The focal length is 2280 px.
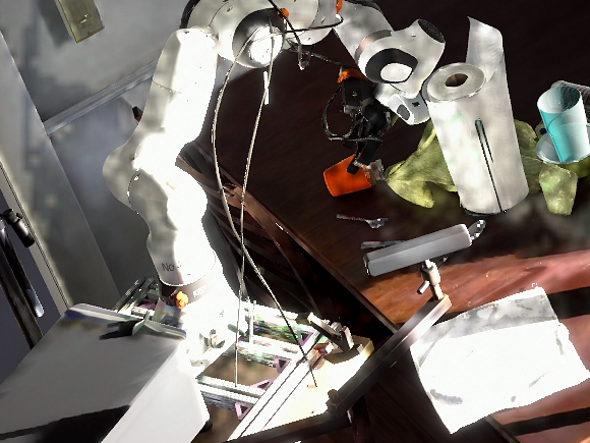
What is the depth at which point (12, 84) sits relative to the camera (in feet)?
15.97

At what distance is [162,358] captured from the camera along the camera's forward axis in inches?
158.76

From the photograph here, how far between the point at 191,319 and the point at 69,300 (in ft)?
3.17

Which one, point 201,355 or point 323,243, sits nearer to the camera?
point 201,355

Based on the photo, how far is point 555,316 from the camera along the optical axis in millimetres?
4206

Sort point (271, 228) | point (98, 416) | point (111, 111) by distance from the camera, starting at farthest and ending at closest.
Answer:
point (111, 111), point (271, 228), point (98, 416)

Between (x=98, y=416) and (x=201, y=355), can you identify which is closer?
(x=98, y=416)

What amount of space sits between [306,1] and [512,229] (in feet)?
2.05

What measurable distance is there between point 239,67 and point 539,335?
1.24 metres

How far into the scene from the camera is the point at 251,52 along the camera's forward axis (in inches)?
158.47

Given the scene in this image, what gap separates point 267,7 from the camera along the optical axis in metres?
4.14

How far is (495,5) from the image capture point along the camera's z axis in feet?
16.57

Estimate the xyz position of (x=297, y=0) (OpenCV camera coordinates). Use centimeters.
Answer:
(0.5, -40.6, 419.1)

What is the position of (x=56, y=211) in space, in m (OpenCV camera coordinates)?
(-0.529, -0.023, 5.061)

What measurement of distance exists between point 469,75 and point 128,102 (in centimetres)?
97.1

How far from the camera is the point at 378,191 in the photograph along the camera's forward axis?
183.27 inches

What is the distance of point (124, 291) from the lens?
5.25 m
